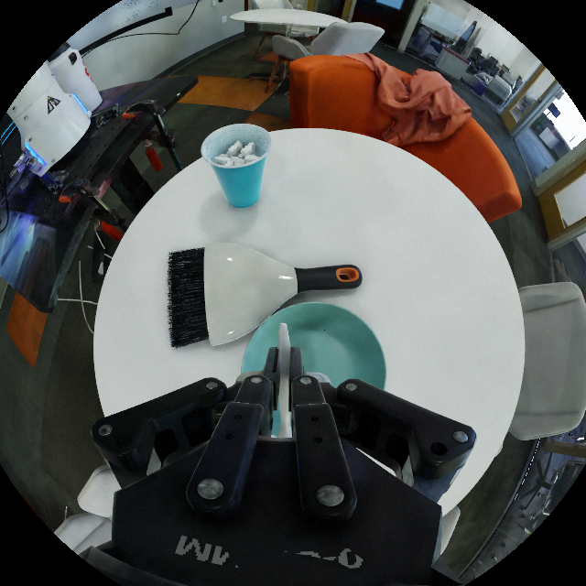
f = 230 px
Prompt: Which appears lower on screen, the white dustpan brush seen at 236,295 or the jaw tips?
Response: the jaw tips

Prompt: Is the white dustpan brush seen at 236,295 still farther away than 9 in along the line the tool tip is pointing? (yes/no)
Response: no

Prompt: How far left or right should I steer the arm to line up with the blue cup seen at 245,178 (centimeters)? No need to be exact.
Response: left: 6 cm

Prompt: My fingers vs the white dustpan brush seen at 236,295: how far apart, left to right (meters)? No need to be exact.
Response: left: 0.07 m

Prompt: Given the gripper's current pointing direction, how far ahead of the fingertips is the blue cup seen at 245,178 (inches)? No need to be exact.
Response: 7 in

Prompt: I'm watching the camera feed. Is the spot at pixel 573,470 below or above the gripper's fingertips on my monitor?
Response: below

